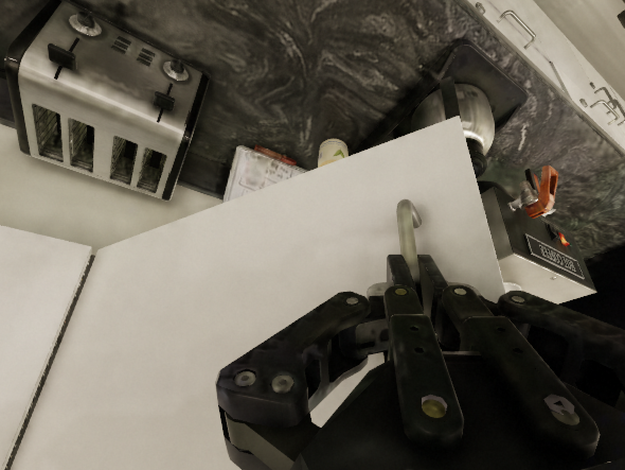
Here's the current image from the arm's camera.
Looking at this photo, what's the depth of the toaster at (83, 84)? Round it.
Approximately 56 cm.
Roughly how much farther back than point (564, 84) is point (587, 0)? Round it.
by 51 cm
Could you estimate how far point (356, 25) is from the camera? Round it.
Estimated at 62 cm.
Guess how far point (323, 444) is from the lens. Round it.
Roughly 7 cm from the viewpoint.
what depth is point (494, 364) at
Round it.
I'd say 8 cm.
